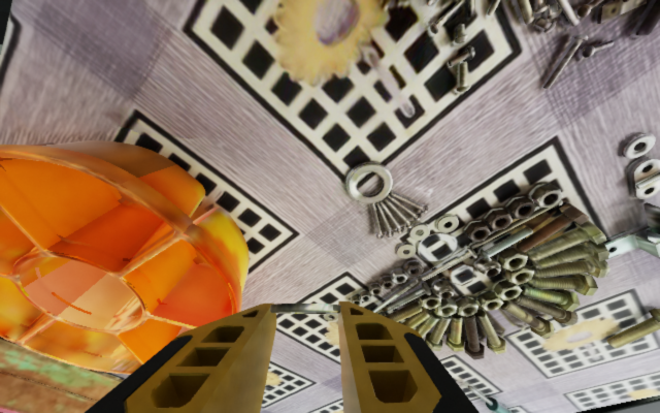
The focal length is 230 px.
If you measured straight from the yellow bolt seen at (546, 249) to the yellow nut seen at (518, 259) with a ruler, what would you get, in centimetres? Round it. 2 cm
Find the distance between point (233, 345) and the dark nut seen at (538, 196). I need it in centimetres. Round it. 20 cm
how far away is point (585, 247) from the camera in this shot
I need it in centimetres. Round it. 17 cm
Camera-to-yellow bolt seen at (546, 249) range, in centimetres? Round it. 18 cm
